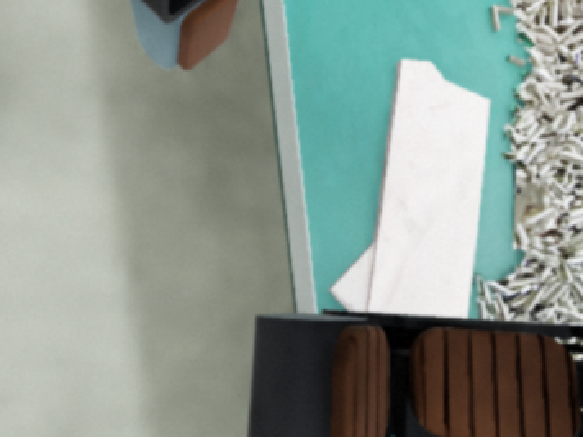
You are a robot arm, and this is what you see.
What distance is the whitish folded sheet @ <442, 141> from the camera at?
That's 9.6 inches.
Give me the range from the camera to point <38, 313>.
It's roughly 29.3 inches from the lens.
From the camera's point of view, is point <235, 36> more than 22 inches away? (Y/N)
Y
Straight-line distance, point <544, 411> to the whitish folded sheet @ <442, 141>?
About 8.3 inches.
Need depth of point <107, 372> from the camera.
31.4 inches or so.
